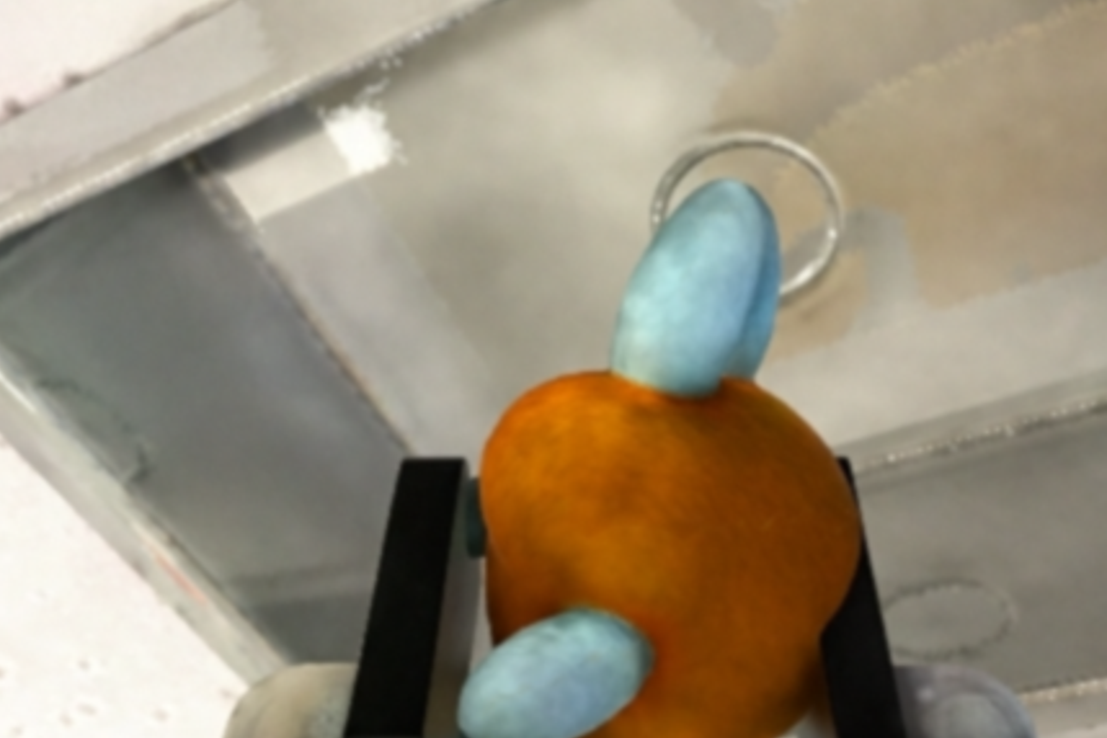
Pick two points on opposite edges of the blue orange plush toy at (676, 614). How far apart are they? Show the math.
Physical span ≈ 3.3 cm
Edge pixels: (485, 588), (818, 634)
Apparent span = sqrt((818 - 485)^2 + (634 - 588)^2) = 336 px
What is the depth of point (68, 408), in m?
0.211
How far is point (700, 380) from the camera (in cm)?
10.8
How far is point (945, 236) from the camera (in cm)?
24.1
